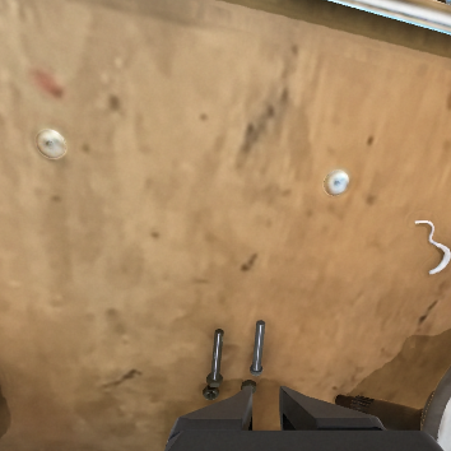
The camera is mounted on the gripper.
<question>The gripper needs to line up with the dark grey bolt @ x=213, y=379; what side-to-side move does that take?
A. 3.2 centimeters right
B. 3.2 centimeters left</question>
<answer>B. 3.2 centimeters left</answer>
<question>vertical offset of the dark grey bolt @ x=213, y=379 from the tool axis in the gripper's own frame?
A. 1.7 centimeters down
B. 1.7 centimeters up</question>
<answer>A. 1.7 centimeters down</answer>
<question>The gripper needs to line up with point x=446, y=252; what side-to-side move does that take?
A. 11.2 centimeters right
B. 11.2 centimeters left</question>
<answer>A. 11.2 centimeters right</answer>
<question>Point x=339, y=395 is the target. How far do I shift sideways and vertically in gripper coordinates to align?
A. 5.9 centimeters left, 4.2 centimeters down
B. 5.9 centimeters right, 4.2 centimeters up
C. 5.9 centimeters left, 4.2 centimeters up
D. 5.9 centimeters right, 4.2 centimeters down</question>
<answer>D. 5.9 centimeters right, 4.2 centimeters down</answer>
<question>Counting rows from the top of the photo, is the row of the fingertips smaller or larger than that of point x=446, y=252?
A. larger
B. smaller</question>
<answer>A. larger</answer>
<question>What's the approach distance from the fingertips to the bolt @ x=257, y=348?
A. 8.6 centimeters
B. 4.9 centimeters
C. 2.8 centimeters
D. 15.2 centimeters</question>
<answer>B. 4.9 centimeters</answer>
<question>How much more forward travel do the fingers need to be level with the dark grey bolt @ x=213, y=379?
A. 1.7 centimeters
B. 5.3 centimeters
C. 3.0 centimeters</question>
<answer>B. 5.3 centimeters</answer>
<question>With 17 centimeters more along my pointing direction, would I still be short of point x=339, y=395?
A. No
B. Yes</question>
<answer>A. No</answer>
